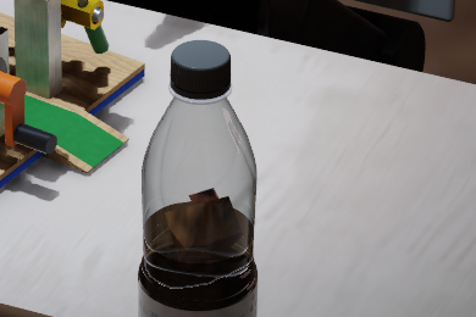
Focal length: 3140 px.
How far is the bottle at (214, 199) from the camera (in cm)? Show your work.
Physical size ~ 6.0 cm
Endpoints: (141, 199), (256, 199)
Size in the image = 256 - 141 = 115 px
Distance = focal length * physical size / size in the image = 3140 * 6.0 / 115 = 163.8 cm
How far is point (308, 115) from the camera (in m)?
1.989
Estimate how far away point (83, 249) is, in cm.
185.5
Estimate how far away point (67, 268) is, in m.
1.838
